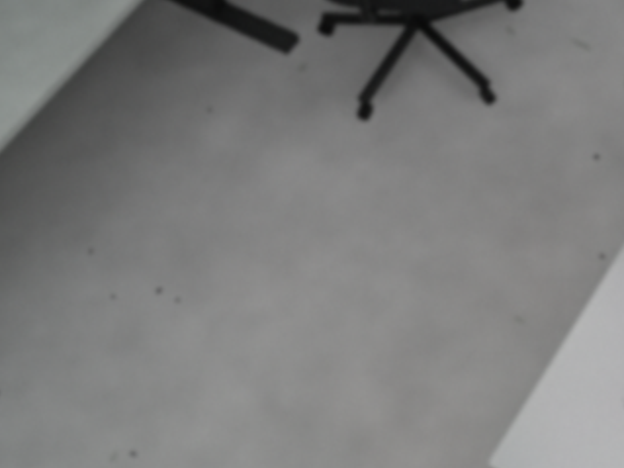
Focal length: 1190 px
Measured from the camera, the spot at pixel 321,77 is 12.0 ft away.
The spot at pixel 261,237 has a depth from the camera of 11.1 ft.
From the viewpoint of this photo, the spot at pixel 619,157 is 10.8 ft away.
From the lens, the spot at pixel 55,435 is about 10.5 ft away.
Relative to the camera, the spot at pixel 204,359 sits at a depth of 10.6 ft.
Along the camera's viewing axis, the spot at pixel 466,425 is 9.8 ft out.
